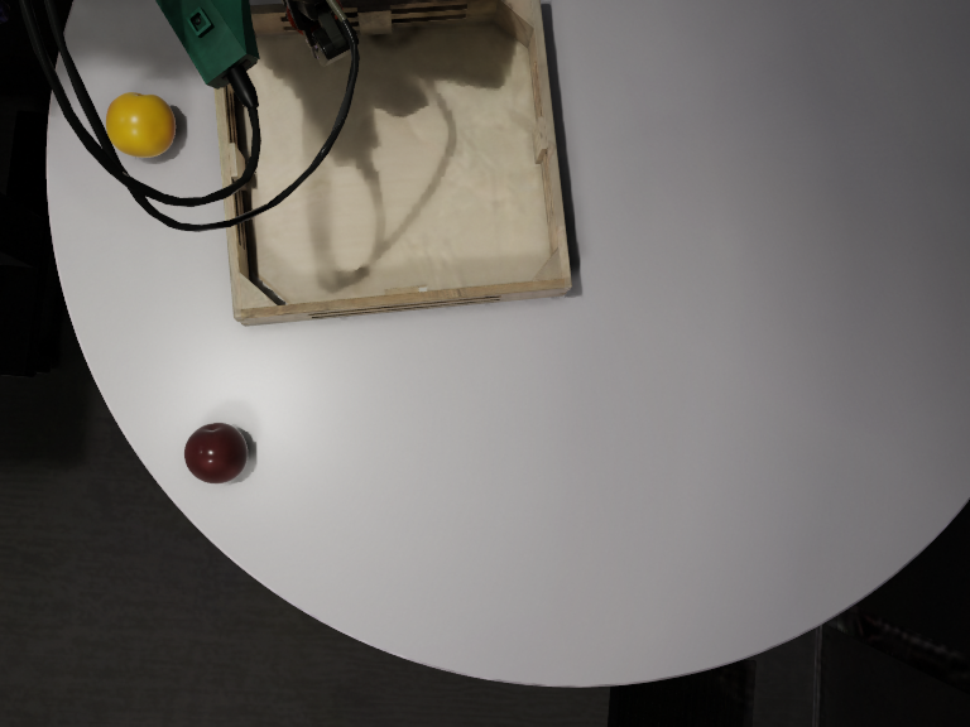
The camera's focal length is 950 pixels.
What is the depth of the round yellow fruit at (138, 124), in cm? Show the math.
Actual span ≈ 5.9 cm
Opposite edges: (106, 124), (175, 124)
Apparent span = 175 − 106 = 69 px
Distance from the camera = focal length × actual span ÷ apparent span = 950 × 5.9 ÷ 69 = 81.2 cm
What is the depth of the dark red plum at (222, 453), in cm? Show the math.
Actual span ≈ 5.3 cm
Opposite edges: (184, 453), (247, 453)
Apparent span = 247 − 184 = 63 px
Distance from the camera = focal length × actual span ÷ apparent span = 950 × 5.3 ÷ 63 = 79.9 cm
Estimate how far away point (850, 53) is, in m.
0.944
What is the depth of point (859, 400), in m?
0.917
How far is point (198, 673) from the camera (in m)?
1.578
